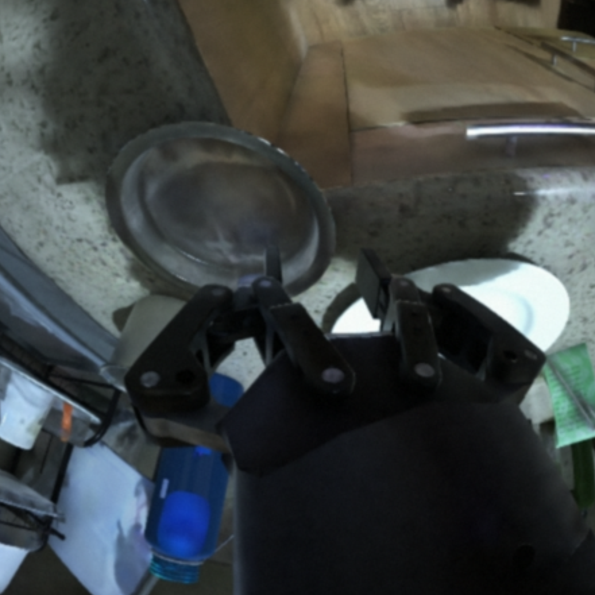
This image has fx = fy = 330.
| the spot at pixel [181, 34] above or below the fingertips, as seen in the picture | above |
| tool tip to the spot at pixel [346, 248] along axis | 3.7 cm |
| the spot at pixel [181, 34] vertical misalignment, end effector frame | 12.2 cm up |
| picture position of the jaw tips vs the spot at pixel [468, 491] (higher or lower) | higher |
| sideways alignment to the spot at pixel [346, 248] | 2.6 cm to the right |
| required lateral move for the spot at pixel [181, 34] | left |
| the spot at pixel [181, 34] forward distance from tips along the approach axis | 1.2 cm |
